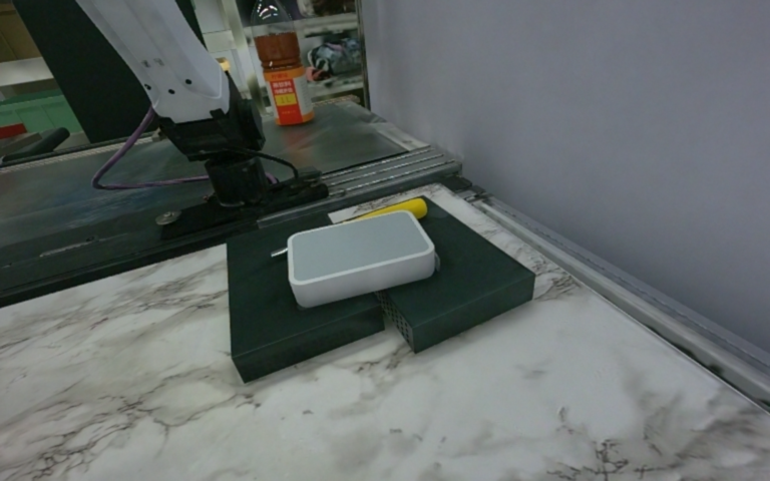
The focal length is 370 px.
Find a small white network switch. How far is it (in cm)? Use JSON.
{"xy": [385, 264], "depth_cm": 25.1}
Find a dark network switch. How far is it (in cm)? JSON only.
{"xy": [262, 299], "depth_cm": 26.9}
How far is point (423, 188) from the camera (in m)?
0.455
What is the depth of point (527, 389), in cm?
21.4
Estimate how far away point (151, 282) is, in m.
0.353
